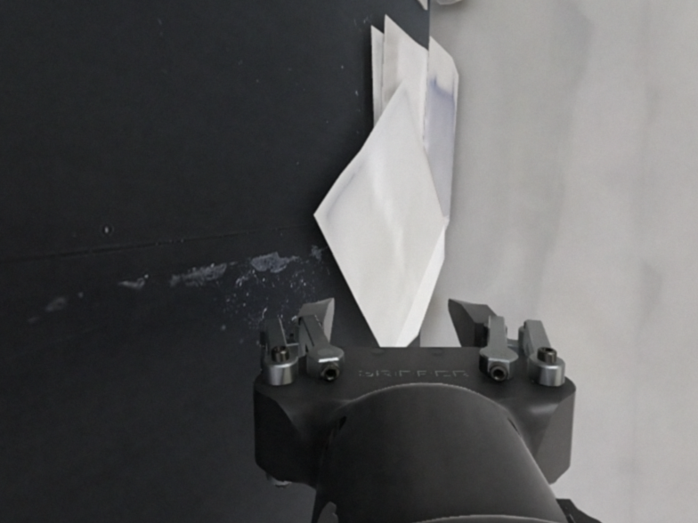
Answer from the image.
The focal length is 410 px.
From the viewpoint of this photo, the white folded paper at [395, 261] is 34 cm away.
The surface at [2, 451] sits 13 cm from the camera.
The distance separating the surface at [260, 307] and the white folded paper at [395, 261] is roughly 15 cm.
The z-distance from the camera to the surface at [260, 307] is 22 cm.
